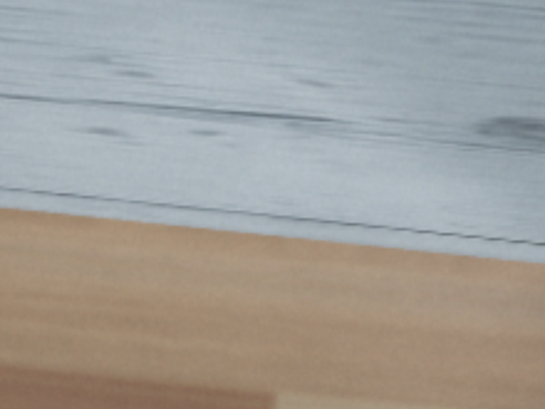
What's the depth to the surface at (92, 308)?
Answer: Its depth is about 228 millimeters.
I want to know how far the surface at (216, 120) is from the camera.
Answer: 165 millimeters from the camera.
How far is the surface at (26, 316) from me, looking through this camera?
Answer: It's roughly 228 millimeters from the lens.
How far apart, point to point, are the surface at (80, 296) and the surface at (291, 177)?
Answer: roughly 49 millimeters
